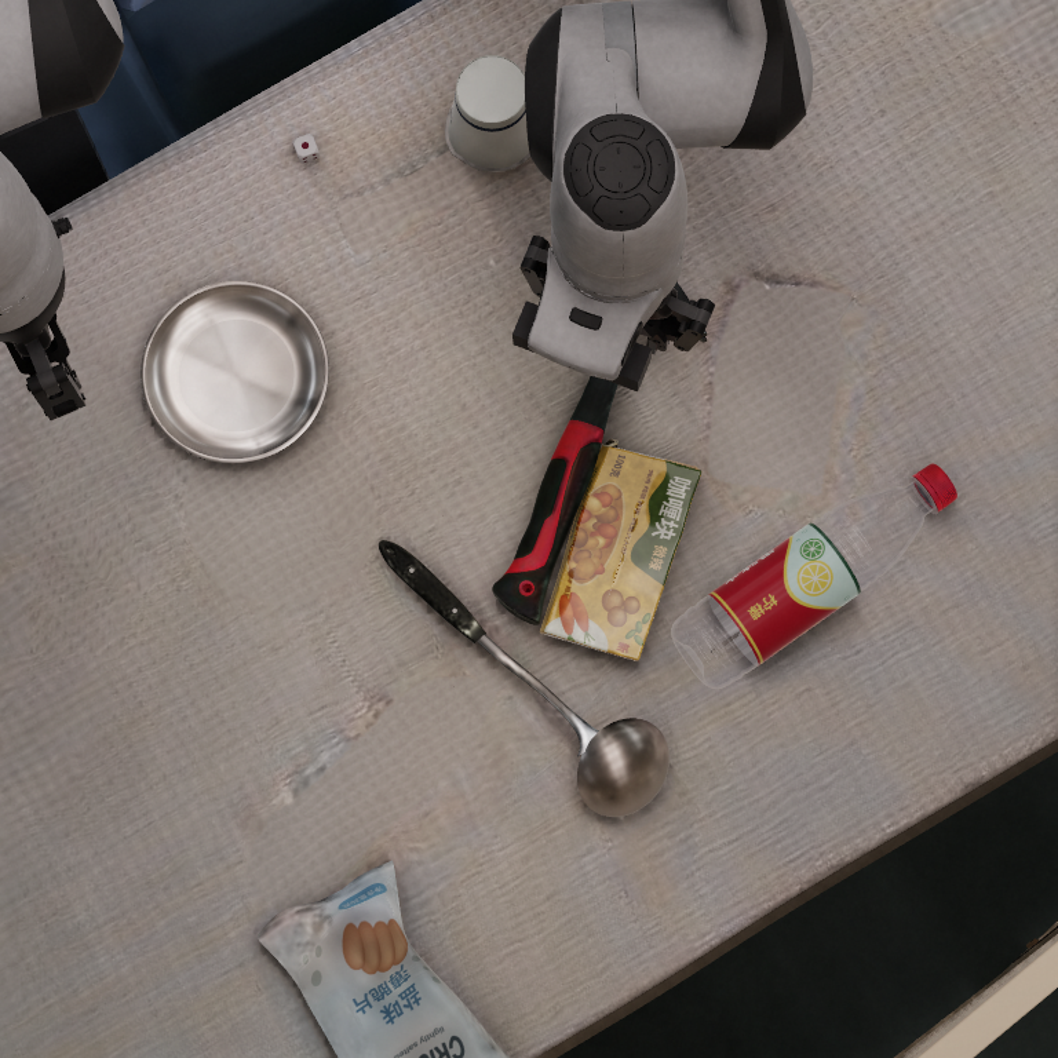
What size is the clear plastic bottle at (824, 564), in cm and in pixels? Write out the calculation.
Actual span ~ 21.6 cm
Edges: (686, 663), (928, 491)
Span in pixels = sqrt((928 - 686)**2 + (663 - 491)**2) = 297 px
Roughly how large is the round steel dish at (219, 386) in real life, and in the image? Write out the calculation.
Actual span ~ 13.9 cm
Edges: (168, 438), (300, 305)
Span in pixels = sqrt((300 - 168)**2 + (438 - 305)**2) = 187 px
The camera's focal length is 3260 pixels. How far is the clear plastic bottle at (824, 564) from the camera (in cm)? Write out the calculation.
Depth = focal length * actual span / span in pixels = 3260 * 21.6 / 297 = 237.1 cm
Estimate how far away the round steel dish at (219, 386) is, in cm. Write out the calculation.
Depth = focal length * actual span / span in pixels = 3260 * 13.9 / 187 = 242.3 cm
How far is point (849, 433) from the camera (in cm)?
239.4
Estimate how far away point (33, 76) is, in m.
1.835
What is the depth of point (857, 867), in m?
2.413
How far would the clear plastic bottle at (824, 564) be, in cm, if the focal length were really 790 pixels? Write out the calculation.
Depth = focal length * actual span / span in pixels = 790 * 21.6 / 297 = 57.5 cm
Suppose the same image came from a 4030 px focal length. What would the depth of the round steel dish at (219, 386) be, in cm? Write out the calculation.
Depth = focal length * actual span / span in pixels = 4030 * 13.9 / 187 = 299.6 cm
